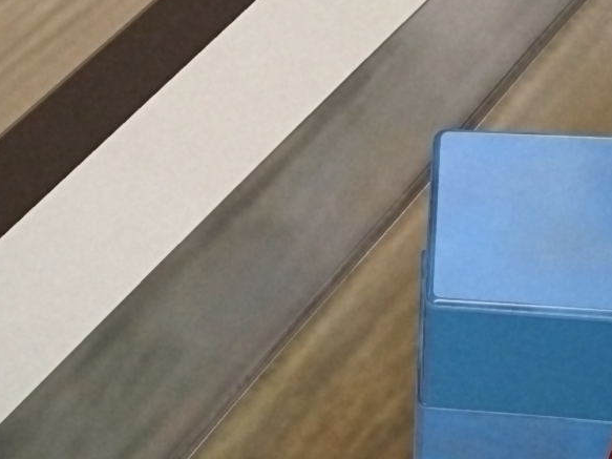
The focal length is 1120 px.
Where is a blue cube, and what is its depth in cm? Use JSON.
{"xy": [567, 309], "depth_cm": 13.9}
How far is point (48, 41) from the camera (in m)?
0.135
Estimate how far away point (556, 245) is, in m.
0.145
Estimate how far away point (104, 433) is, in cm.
24.0
